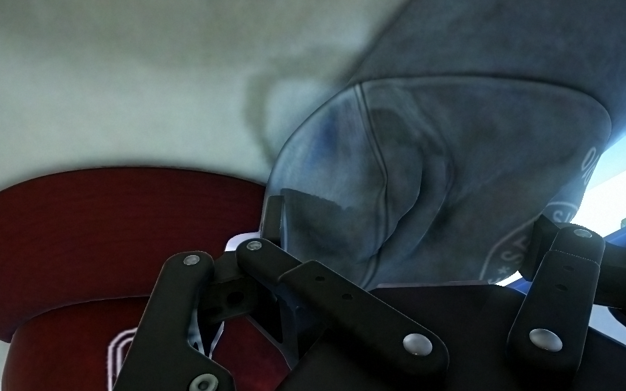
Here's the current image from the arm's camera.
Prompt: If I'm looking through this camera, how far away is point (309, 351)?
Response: 7.9 cm

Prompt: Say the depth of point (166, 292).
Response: 9.3 cm

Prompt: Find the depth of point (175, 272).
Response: 10.1 cm

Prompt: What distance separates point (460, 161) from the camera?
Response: 13.4 cm

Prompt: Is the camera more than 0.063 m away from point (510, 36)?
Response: Yes

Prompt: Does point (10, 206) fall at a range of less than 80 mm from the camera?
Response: No

